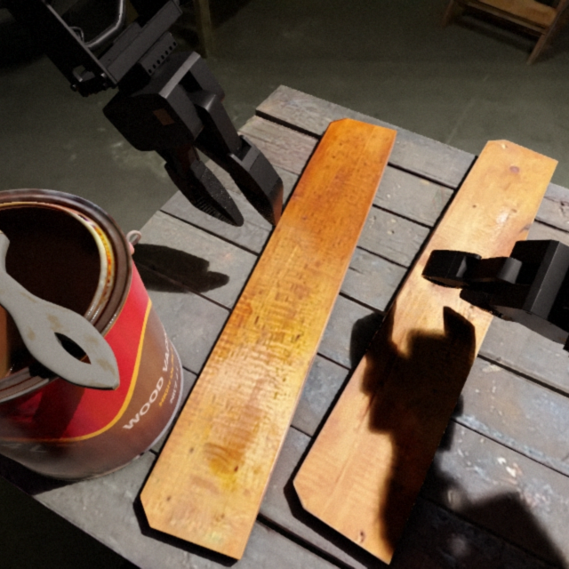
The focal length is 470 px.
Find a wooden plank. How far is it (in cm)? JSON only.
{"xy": [220, 513], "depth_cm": 39.6}
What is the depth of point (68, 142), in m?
1.821
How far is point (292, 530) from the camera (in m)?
0.408
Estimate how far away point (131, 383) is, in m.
0.352
